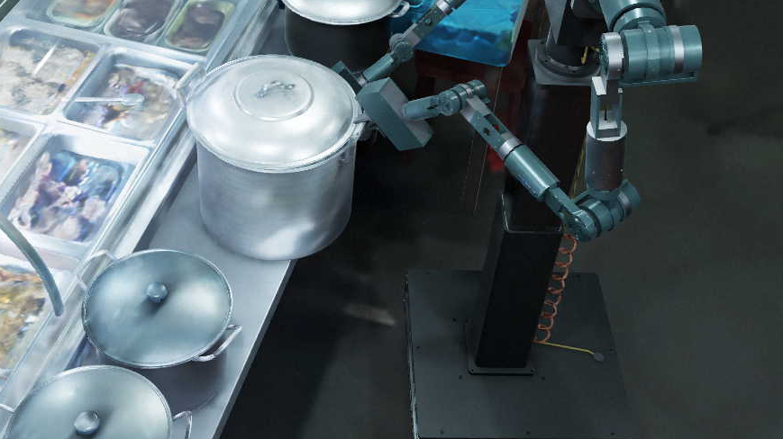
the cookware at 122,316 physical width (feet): 1
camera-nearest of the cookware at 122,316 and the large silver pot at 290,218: cookware
